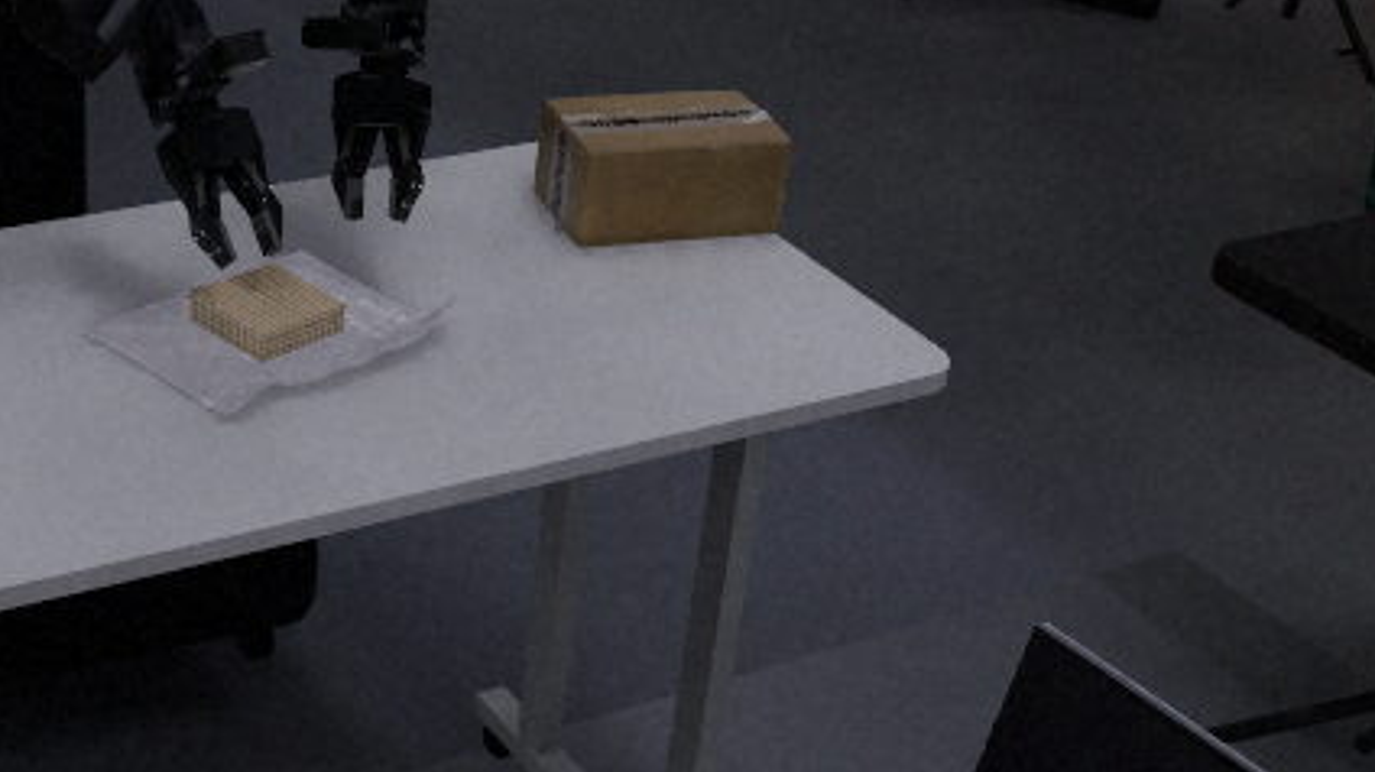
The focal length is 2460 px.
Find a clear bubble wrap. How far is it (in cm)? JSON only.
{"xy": [192, 351], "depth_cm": 221.7}
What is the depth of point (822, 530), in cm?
358.7
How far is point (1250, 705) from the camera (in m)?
3.27
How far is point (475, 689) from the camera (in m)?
3.19
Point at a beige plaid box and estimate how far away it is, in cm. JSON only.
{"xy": [238, 316], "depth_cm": 221.2}
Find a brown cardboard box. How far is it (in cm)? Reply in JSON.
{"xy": [608, 186], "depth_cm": 242.9}
